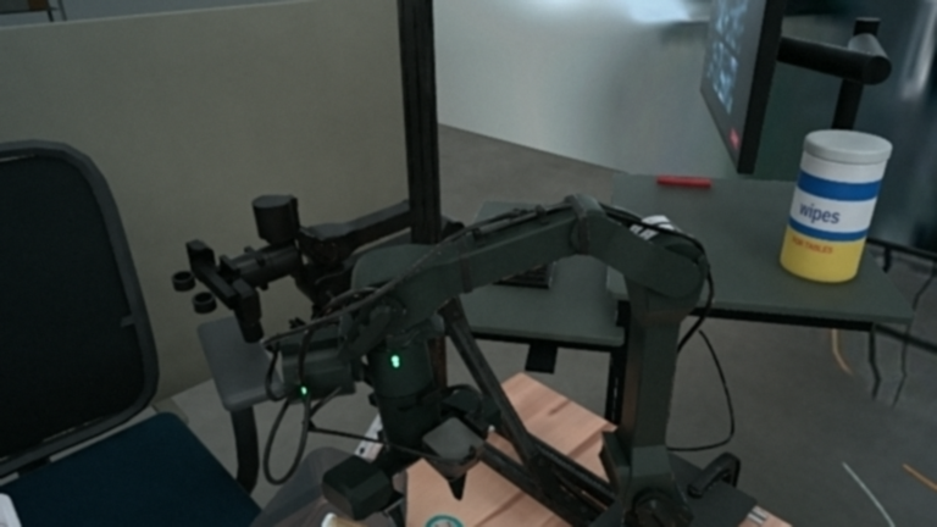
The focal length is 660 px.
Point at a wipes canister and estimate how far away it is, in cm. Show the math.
Pixel: (843, 164)
Opposite edges: (820, 281), (850, 131)
Size in pixels = √((850 - 820)² + (281 - 131)²) = 153 px
Physical size ≈ 24.1 cm
Distance from the camera = focal length · physical size / size in pixels = 660 · 24.1 / 153 = 104.0 cm
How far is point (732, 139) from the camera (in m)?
1.020
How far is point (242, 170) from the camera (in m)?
2.323
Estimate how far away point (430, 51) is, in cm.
74.4
